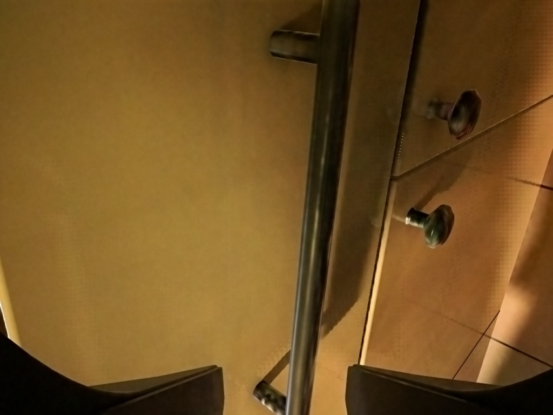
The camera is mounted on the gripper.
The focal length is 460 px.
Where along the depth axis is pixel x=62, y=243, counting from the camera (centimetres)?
12.2 centimetres
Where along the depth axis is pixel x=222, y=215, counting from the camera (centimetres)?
16.8 centimetres
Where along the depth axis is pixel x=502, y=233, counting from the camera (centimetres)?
61.1 centimetres
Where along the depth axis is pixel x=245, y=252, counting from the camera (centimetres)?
18.6 centimetres
